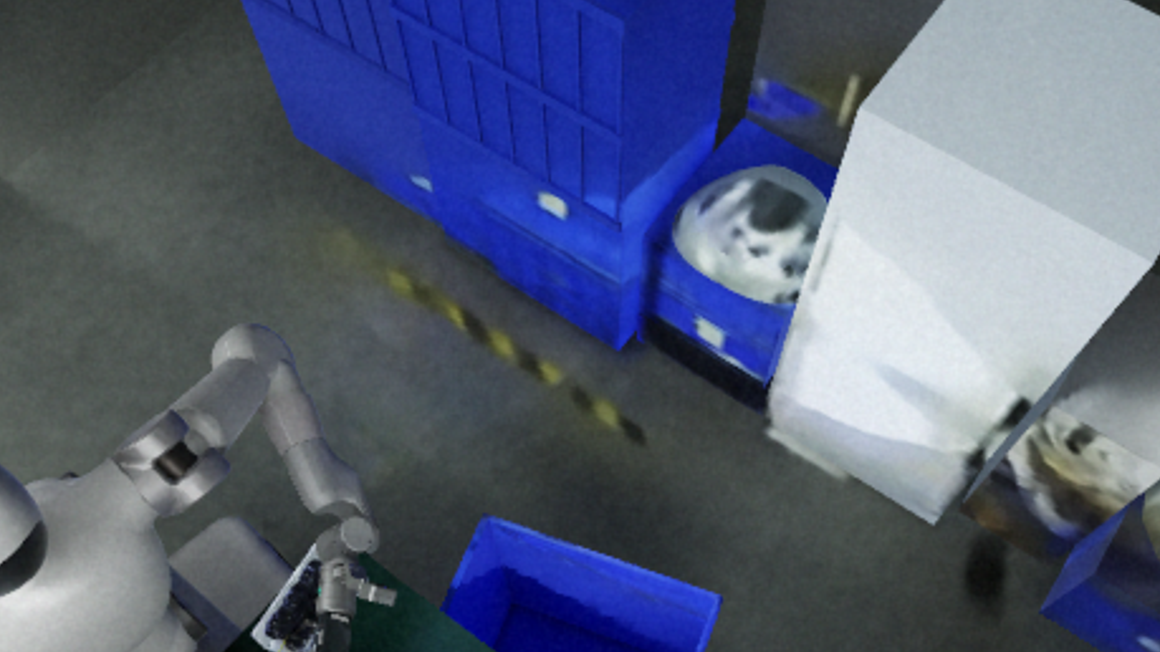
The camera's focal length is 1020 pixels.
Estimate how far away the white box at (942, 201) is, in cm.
172.5
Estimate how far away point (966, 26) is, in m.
1.791
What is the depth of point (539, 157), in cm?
231.0
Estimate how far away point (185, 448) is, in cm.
141.4
